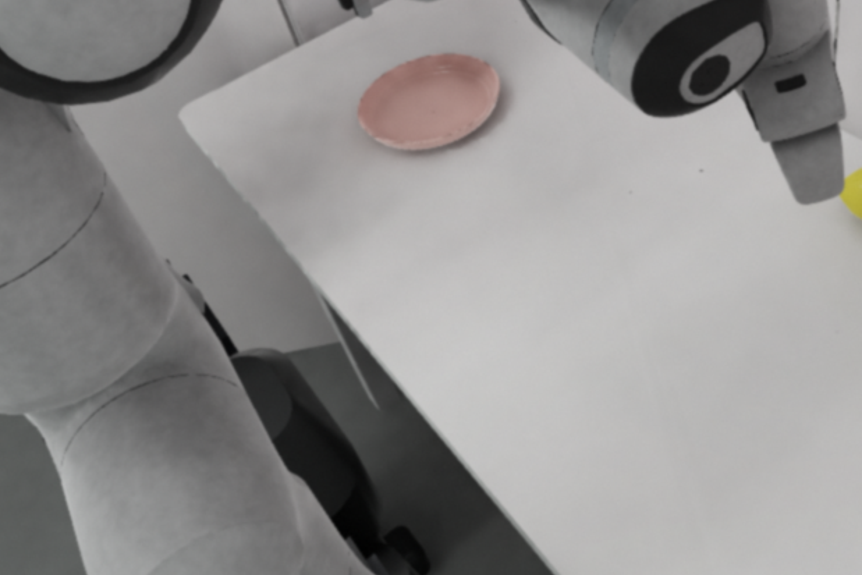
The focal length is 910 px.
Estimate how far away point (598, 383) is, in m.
0.88
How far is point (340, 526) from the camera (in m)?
0.91
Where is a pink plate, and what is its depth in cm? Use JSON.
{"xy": [436, 103], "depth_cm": 124.7}
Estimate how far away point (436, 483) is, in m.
1.67
